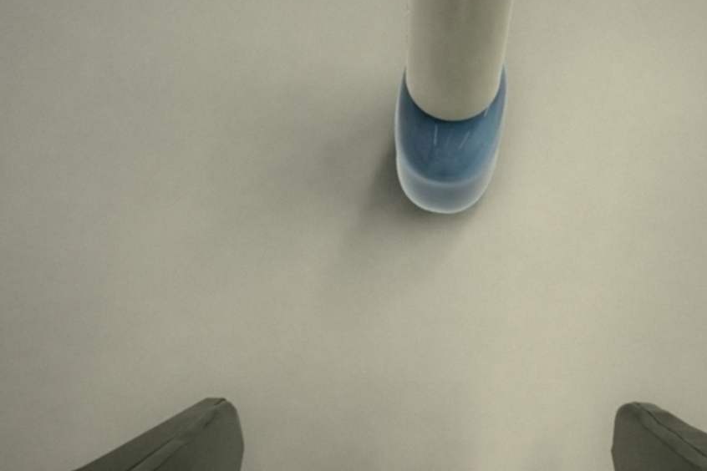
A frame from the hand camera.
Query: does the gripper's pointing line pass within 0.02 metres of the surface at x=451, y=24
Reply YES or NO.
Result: NO.
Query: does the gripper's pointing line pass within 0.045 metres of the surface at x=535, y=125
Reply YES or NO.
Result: YES.
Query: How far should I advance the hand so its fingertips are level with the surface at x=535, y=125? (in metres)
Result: Roughly 0.086 metres.
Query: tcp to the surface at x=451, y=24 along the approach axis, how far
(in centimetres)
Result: The surface at x=451, y=24 is 3.0 centimetres ahead.
